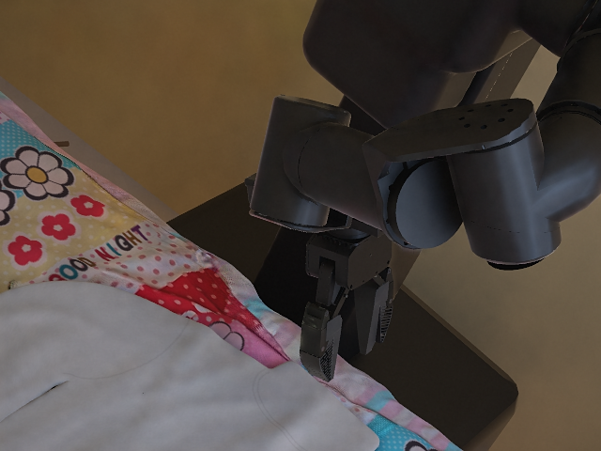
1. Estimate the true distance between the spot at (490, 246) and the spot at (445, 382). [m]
approx. 1.01 m
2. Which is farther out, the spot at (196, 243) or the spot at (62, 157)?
the spot at (196, 243)
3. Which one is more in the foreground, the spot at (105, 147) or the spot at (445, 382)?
the spot at (445, 382)
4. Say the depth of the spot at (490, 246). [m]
approx. 1.14 m
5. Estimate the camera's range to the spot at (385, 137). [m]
approx. 1.14 m
